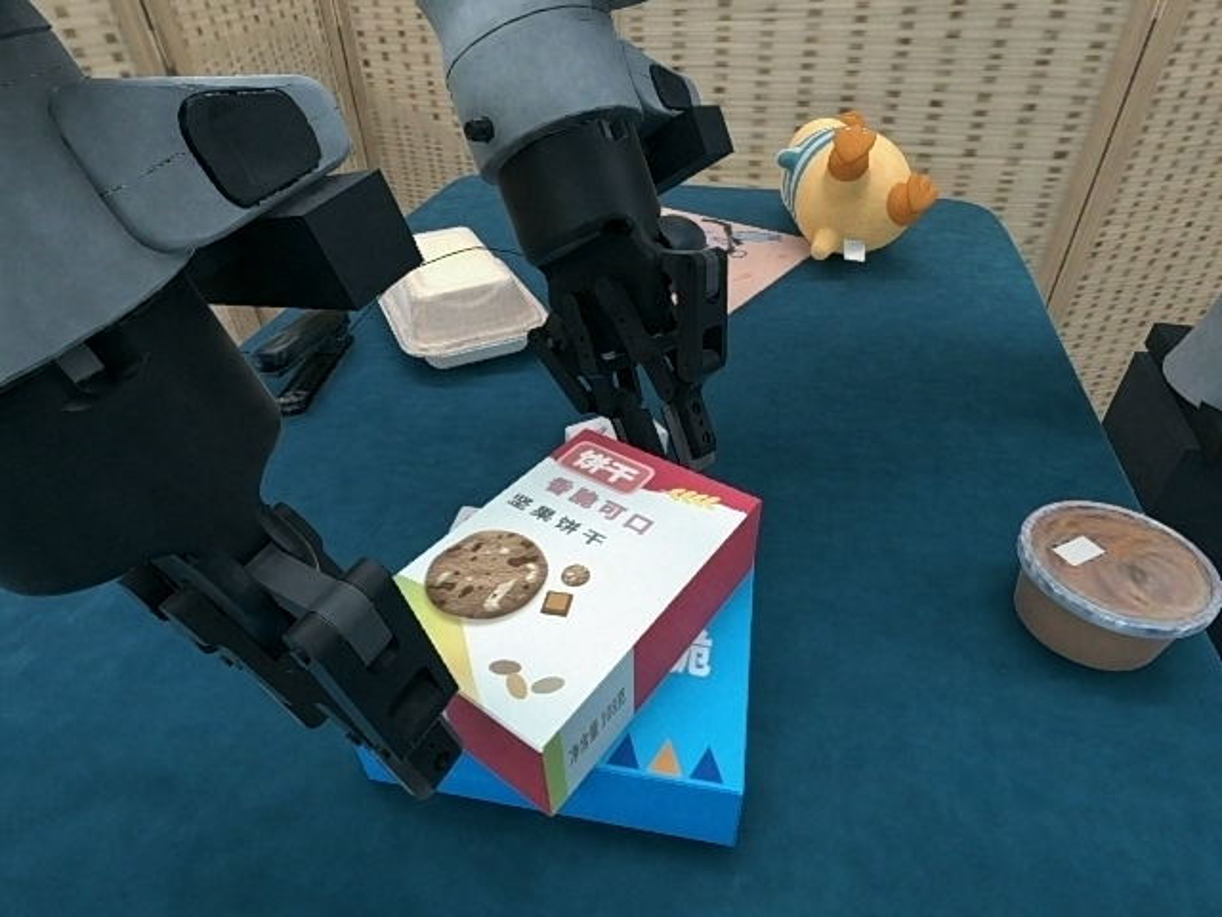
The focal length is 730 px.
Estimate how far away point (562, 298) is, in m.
0.389
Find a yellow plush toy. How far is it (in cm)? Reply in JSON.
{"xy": [848, 199], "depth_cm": 69.9}
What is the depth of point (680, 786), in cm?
28.1
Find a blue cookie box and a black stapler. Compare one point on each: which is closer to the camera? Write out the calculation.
Blue cookie box: pixel (699, 732), depth: about 29.7 cm
Black stapler: pixel (321, 363), depth: about 61.2 cm
Depths: 29.7 < 61.2
Closer: blue cookie box
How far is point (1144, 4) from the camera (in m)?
1.040
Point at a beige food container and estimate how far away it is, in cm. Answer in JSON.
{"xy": [478, 354], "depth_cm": 61.4}
